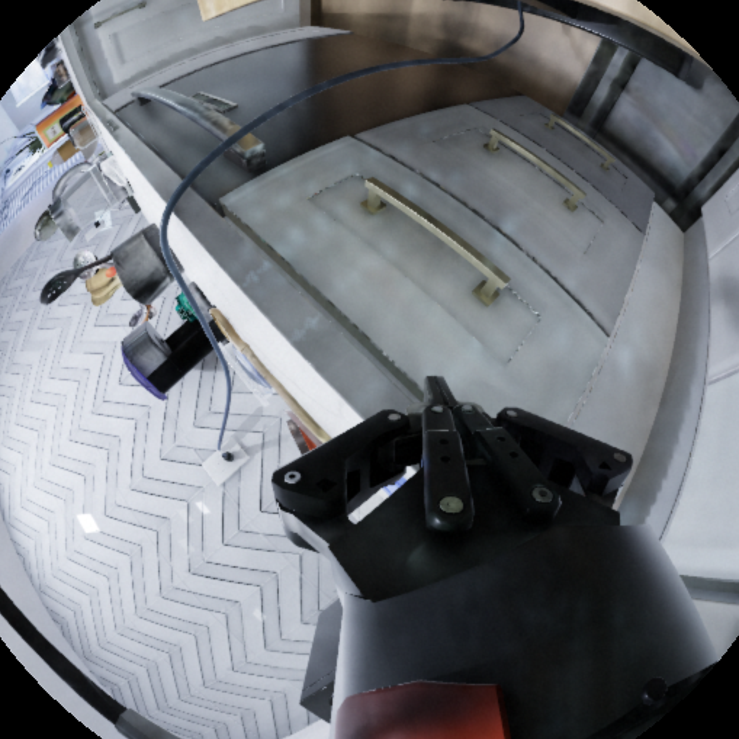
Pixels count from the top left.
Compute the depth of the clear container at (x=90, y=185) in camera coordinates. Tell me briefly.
47.5 cm.
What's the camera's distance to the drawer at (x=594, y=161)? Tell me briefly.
It's about 39.8 cm away.
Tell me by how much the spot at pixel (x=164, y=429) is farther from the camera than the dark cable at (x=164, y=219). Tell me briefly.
The spot at pixel (x=164, y=429) sits 53.8 cm further back.
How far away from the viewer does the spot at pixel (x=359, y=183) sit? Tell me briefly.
Looks like 28.6 cm.
